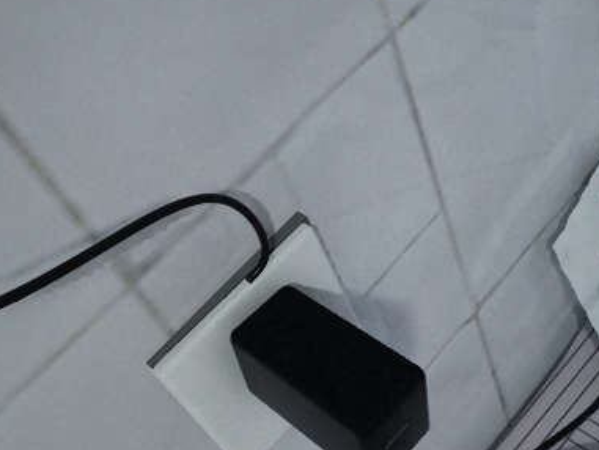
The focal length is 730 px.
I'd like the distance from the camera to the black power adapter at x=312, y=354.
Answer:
I'd say 265 millimeters.
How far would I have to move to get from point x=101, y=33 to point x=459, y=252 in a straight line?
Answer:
My estimate is 249 millimeters.
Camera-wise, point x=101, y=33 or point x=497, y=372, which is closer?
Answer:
It looks like point x=101, y=33 is nearer.
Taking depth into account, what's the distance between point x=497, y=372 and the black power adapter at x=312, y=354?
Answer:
~264 millimeters
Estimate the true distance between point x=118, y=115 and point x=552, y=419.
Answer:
Roughly 400 millimeters.
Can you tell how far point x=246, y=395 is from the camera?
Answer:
I'd say 309 millimeters.
